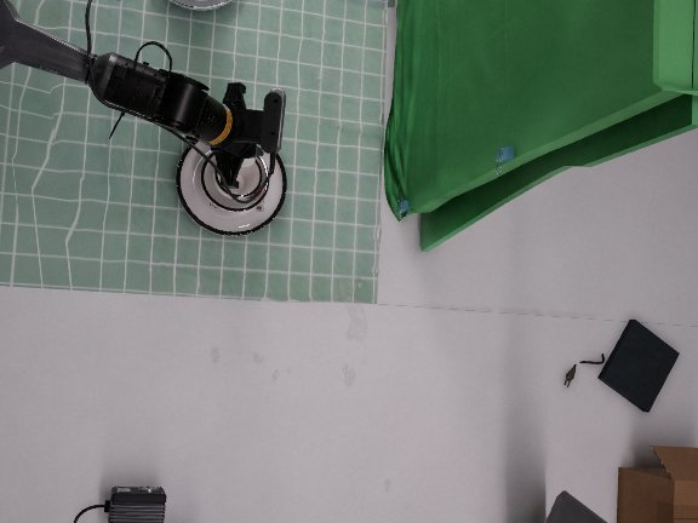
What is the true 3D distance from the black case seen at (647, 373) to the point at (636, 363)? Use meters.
About 0.03 m.
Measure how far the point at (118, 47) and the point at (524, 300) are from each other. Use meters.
About 0.85 m.
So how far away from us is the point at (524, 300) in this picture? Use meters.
About 1.60 m.
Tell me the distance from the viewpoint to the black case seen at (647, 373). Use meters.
About 1.65 m.
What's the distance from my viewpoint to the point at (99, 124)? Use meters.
About 1.42 m.
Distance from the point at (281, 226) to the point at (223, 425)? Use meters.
About 0.35 m.
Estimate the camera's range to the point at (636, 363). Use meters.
About 1.64 m.
